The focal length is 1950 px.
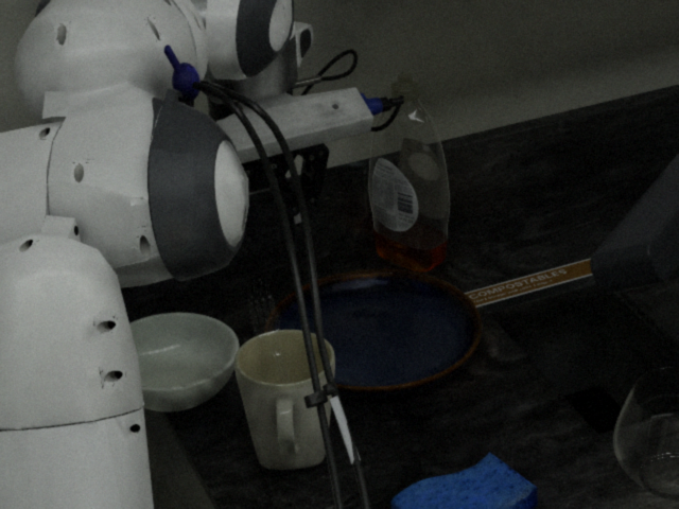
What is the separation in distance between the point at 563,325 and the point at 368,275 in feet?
0.74

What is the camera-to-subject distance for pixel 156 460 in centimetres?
202.9

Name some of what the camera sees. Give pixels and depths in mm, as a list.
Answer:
- clear utensil [266,328]: 1851 mm
- clear soap bottle [422,210]: 2091 mm

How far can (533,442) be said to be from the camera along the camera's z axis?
1869 mm

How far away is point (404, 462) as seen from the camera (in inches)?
72.89

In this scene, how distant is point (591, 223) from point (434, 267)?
0.20 metres

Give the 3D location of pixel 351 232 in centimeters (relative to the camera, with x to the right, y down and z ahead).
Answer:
(1.4, -2.4, 218.2)

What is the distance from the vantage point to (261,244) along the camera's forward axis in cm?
214.3

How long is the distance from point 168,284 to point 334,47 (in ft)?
1.03

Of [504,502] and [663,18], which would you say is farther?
[663,18]

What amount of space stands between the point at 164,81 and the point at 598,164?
107.1 cm

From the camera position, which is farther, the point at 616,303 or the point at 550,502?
the point at 616,303

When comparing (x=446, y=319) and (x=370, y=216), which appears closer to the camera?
(x=446, y=319)

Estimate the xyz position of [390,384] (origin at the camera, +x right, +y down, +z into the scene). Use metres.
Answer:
(0.051, 0.130, 1.945)

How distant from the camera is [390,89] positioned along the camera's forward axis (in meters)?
2.14

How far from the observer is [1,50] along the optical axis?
193.6 cm

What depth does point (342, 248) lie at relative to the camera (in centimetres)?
218.8

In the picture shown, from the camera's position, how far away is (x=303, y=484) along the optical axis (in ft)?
6.01
